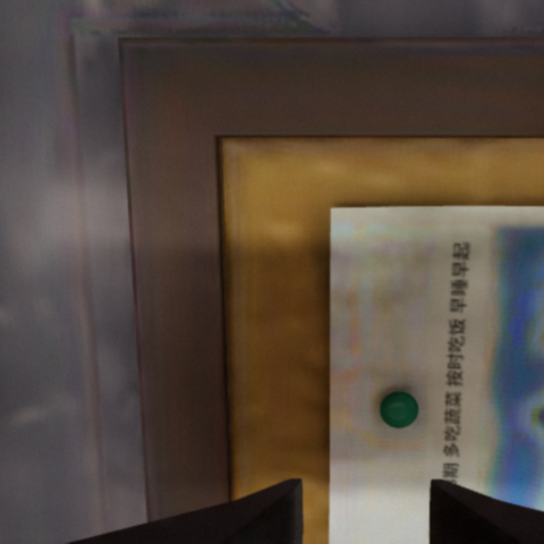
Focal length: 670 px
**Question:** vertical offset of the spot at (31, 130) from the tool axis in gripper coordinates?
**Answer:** 7.8 centimetres up

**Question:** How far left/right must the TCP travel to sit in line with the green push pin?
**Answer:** 1.1 centimetres right

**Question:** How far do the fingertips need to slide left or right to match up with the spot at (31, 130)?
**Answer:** 9.8 centimetres left

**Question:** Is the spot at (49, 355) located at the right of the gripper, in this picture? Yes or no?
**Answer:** No

